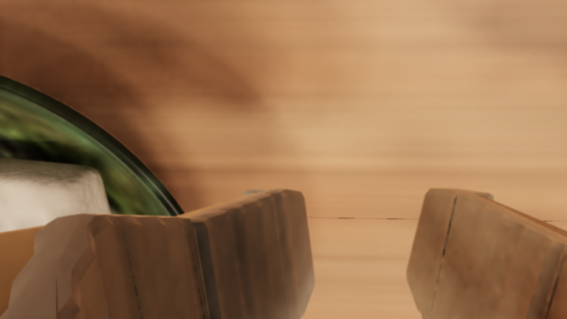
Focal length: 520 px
What distance separates the spot at pixel (184, 176) from the camera?
1) 23 centimetres
2) 14 centimetres
1

Range to the spot at pixel (74, 32)?
1) 94 centimetres
2) 43 centimetres
3) 20 centimetres
4) 203 centimetres
3

Answer this for the image: the spot at pixel (369, 14) closer to the camera than the spot at pixel (417, 176)?
1) No
2) Yes
2

If you stretched a string from the spot at pixel (521, 73) straight to the spot at pixel (35, 147), how long would it be?
1) 11 centimetres
2) 19 centimetres
3) 34 centimetres
2

